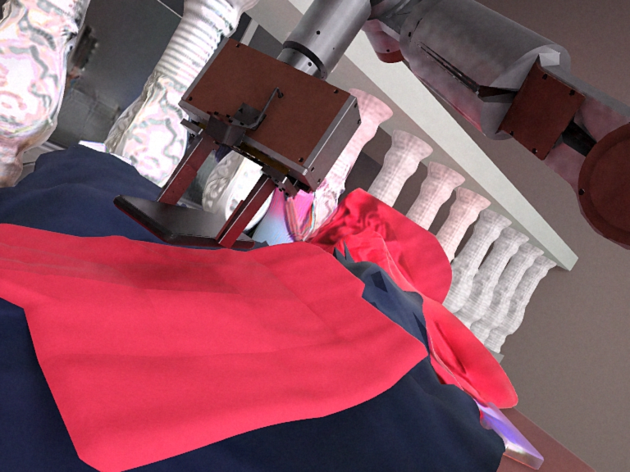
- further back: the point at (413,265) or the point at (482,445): the point at (413,265)
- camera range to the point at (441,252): 47 inches
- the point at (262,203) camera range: 14 inches
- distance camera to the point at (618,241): 9 inches
